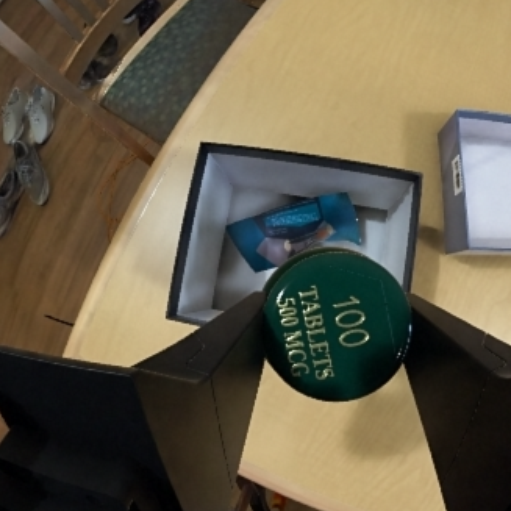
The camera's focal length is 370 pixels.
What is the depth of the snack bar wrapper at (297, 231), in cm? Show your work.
Real size ≈ 11.2 cm
Endpoints: (235, 248), (356, 215)
Size in the image = √((356 − 235)² + (248 − 215)²) = 125 px
Distance from the camera = focal length × real size / size in the image = 370 × 11.2 / 125 = 33.2 cm
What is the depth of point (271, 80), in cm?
35.5
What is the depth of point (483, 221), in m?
0.332
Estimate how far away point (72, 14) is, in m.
1.247
